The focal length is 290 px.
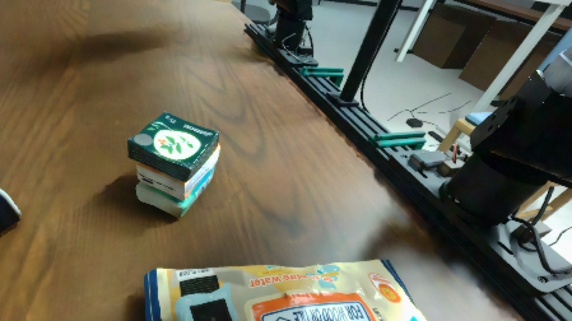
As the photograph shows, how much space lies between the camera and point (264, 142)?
41.6 centimetres

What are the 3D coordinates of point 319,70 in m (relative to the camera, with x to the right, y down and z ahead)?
(0.055, -0.172, 0.605)

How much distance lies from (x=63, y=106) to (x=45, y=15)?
0.417 m

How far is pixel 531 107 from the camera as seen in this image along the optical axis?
0.261 meters

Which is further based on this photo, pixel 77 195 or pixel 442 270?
pixel 442 270

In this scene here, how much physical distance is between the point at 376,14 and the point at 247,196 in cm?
32.1

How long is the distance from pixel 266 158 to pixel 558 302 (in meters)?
0.312

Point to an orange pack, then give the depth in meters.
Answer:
[148, 175], 0.249 meters

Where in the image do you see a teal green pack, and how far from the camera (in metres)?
(172, 206), 0.257 metres

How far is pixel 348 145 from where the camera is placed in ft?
1.519

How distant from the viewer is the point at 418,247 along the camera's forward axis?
0.327 metres

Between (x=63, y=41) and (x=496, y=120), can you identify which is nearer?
(x=496, y=120)

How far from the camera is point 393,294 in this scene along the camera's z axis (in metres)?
0.235

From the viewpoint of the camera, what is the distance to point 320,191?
360 millimetres

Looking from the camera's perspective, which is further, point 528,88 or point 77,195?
point 528,88

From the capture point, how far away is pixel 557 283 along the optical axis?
0.953 feet

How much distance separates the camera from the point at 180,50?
2.026 feet

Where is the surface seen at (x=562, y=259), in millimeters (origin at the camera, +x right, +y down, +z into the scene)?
(262, 99, 320)

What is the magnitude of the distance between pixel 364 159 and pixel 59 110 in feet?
1.409

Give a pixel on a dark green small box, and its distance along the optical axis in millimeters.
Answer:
[173,156], 239 millimeters
